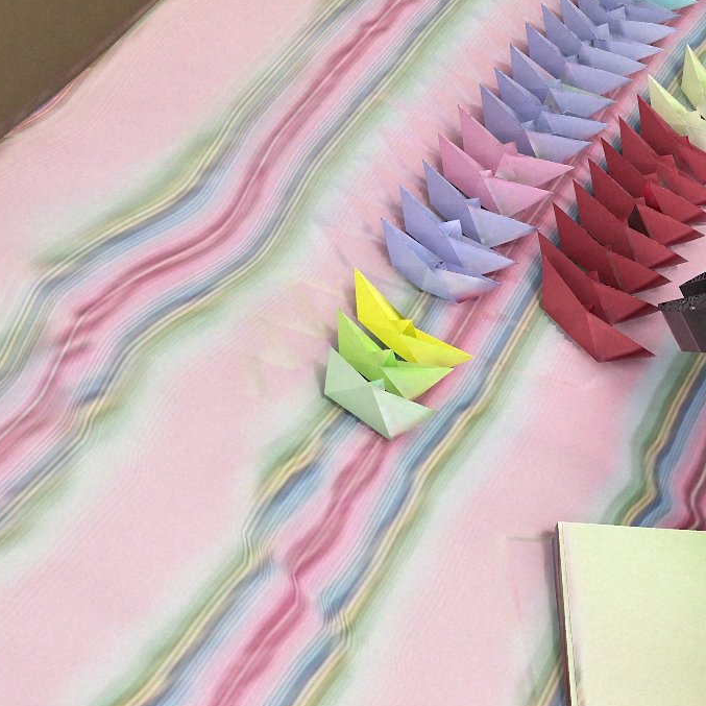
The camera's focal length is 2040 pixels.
Q: What's the distance to the pink paper boat near column 482, row 187 from the camera position?
A: ~130 centimeters
Q: How far does the camera sit from the spot at column 68, row 391?
A: ~113 centimeters
Q: The red paper boat near column 564, row 305 — depth?
A: ~126 centimeters
Q: please estimate depth for the yellow paper boat near column 400, row 341
A: ~121 centimeters
